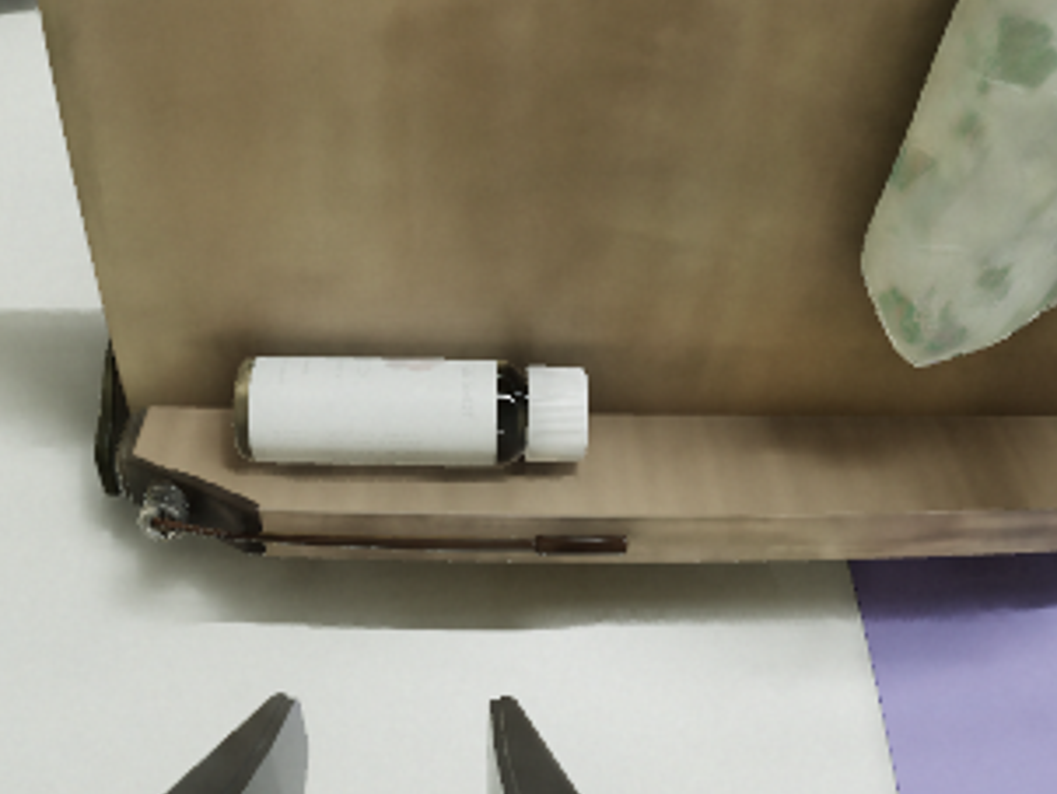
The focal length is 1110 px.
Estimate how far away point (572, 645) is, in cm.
26.6
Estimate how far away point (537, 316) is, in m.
0.247
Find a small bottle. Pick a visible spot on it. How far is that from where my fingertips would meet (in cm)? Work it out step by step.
Where the fingertips would meet: at (395, 718), depth ≈ 11.8 cm
Small bottle: at (523, 414), depth ≈ 24.1 cm
Forward = object depth - fingertip depth = 24.1 - 11.8 = 12.3 cm
Right of the fingertips ≈ 2.1 cm
Down from the fingertips ≈ -2.8 cm
Straight-line distance = √(forward² + right² + down²) = √(12.3² + 2.1² + (-2.8)²) = 12.8 cm
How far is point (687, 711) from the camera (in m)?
0.259
